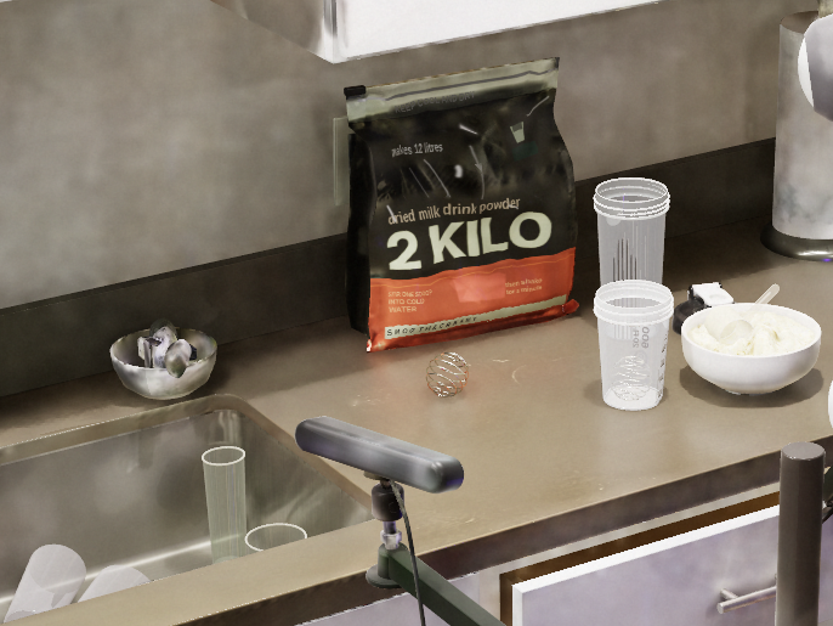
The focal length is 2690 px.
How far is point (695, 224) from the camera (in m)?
3.67
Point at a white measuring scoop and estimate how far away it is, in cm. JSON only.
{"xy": [727, 320], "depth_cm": 318.3}
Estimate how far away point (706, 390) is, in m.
3.19
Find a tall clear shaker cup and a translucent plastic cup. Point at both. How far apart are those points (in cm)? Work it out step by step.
Tall clear shaker cup: at (622, 241), depth ~ 326.6 cm
Translucent plastic cup: at (628, 362), depth ~ 311.0 cm
Gap across the image ~ 15.3 cm
Depth gap = 326.6 - 311.0 = 15.6 cm
Distance = sqrt(gap across the image**2 + depth gap**2) = sqrt(15.3**2 + 15.6**2) = 21.9 cm
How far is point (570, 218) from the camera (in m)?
3.33
